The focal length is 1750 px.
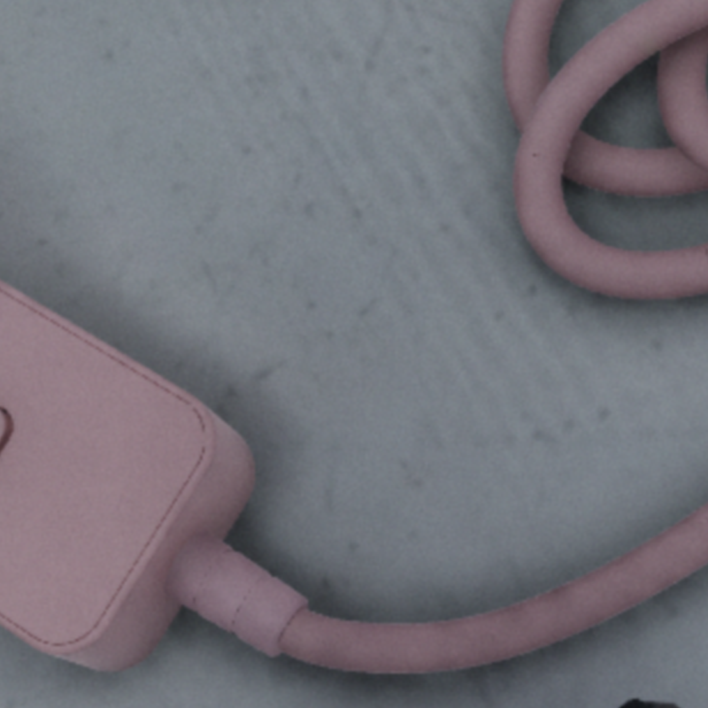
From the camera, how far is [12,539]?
0.258 metres

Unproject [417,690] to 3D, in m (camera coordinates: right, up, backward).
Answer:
(0.010, -0.052, -0.270)

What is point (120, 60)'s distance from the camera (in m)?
0.306

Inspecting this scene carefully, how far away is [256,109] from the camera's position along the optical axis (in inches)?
11.80

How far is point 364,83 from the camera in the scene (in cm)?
29.8

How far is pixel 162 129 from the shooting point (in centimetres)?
30.2

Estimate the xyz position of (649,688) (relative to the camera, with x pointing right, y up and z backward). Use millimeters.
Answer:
(44, -50, -265)

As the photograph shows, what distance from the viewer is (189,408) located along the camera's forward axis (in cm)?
25.9

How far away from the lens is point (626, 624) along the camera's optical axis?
26.8 centimetres

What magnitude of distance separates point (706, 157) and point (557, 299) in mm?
32

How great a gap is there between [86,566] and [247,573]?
25 millimetres

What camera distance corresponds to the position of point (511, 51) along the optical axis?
28.7cm
